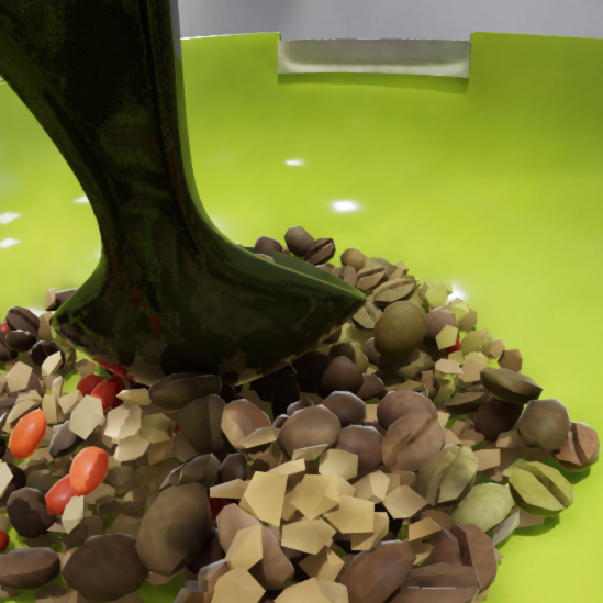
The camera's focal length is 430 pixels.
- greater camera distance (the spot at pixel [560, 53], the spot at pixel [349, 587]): spot at pixel [560, 53]
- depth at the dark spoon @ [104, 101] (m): 0.032
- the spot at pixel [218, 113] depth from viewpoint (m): 0.134
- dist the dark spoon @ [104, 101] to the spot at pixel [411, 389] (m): 0.061
